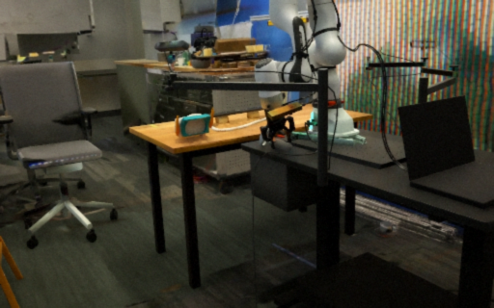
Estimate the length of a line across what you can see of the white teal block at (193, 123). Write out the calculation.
Real size ~ 18.9 cm
Edges: (174, 128), (213, 120)
Size in pixels = sqrt((213 - 174)**2 + (128 - 120)**2) = 40 px
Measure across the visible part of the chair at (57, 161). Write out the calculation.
Real size ~ 105.2 cm
Edges: (38, 62), (68, 216)
Size in pixels = sqrt((68 - 38)**2 + (216 - 62)**2) = 157 px
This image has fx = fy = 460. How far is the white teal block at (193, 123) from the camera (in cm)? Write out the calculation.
Distance from the camera = focal length * real size / size in pixels = 460 * 18.9 / 40 = 217.3 cm
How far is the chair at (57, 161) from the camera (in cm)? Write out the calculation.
Distance from the camera = focal length * real size / size in pixels = 460 * 105.2 / 157 = 308.2 cm
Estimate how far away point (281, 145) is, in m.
1.86
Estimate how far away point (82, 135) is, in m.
3.19
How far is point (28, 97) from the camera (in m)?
3.04
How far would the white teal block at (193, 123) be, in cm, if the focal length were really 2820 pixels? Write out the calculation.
Distance from the camera = focal length * real size / size in pixels = 2820 * 18.9 / 40 = 1332.4 cm
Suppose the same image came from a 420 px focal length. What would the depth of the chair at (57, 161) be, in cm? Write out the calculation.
Distance from the camera = focal length * real size / size in pixels = 420 * 105.2 / 157 = 281.4 cm
